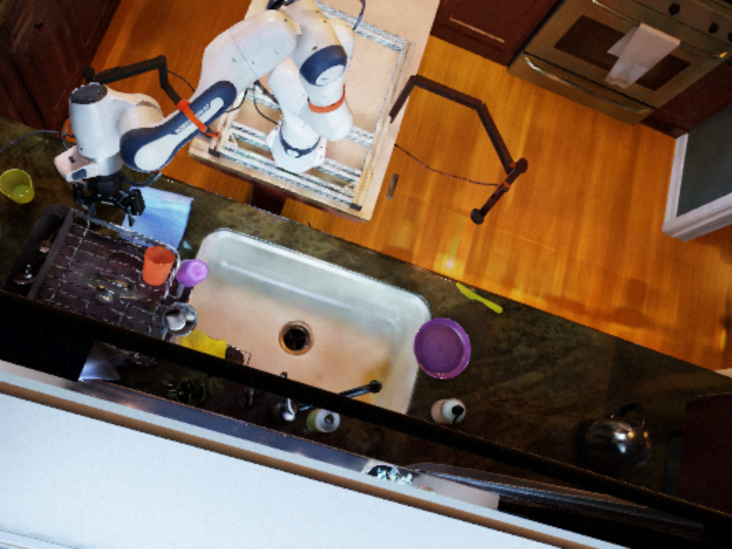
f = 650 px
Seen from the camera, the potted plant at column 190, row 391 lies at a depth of 1.72 metres.
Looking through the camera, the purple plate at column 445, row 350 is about 1.97 metres away.
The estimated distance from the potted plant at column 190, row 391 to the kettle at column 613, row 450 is 1.19 metres.
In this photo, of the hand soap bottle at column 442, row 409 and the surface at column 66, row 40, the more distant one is the surface at column 66, row 40.
